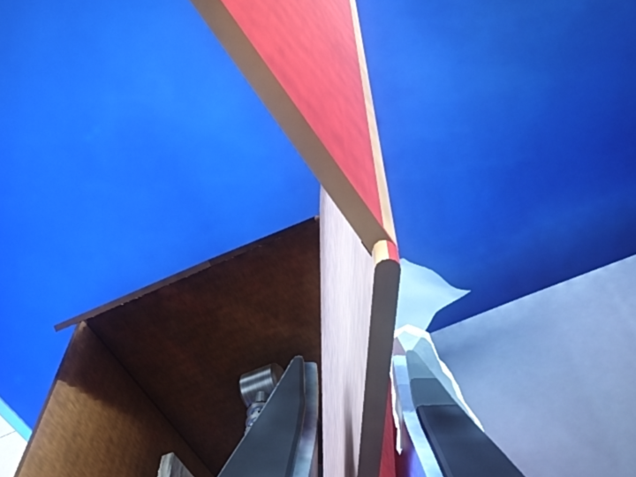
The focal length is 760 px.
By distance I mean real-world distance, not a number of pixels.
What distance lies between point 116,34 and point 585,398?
0.982ft

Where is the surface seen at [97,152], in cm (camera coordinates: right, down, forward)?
(-11.9, -4.6, 41.2)

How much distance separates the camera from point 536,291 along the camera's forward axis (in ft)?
1.53

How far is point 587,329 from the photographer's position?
0.42 m

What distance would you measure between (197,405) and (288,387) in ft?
0.94

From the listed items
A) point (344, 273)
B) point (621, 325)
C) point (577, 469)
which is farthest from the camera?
point (621, 325)

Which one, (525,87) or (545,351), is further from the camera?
(545,351)

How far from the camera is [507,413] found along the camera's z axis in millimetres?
404

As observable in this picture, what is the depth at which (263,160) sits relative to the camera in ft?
1.37

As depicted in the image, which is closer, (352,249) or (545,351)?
(352,249)

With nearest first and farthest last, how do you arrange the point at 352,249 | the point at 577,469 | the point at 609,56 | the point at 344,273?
the point at 352,249 → the point at 344,273 → the point at 577,469 → the point at 609,56

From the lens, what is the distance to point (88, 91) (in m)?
0.39

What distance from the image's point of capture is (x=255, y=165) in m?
0.42

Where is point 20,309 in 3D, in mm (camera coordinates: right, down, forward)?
(-181, 43, 465)

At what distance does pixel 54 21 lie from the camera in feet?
1.23

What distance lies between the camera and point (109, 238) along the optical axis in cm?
44.0

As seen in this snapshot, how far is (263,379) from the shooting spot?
0.33m

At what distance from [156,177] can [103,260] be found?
0.07 m

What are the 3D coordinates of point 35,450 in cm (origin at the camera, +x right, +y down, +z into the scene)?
(-10.4, 7.8, 28.1)

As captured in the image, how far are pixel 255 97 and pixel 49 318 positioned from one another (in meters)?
0.19

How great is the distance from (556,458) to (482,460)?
31.3cm

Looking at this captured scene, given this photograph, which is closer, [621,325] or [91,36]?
[91,36]

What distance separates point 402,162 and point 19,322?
25.3 centimetres
